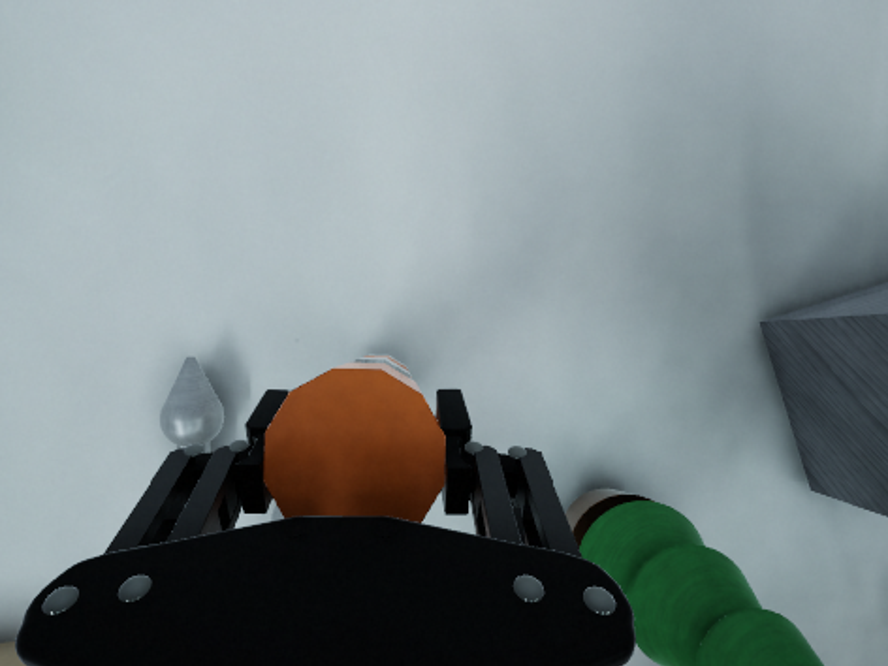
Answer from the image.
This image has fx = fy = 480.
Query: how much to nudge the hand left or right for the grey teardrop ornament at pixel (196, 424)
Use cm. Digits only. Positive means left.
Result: 9.6
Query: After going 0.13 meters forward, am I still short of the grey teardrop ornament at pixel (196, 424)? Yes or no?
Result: No.
